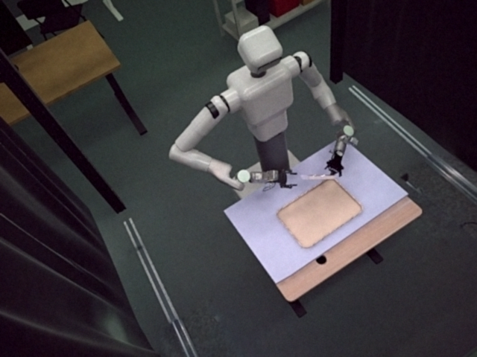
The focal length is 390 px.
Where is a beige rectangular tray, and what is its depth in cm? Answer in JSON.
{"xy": [337, 207], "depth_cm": 199.2}
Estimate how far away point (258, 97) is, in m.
1.714
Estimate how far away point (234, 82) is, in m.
1.746
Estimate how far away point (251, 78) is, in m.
1.729
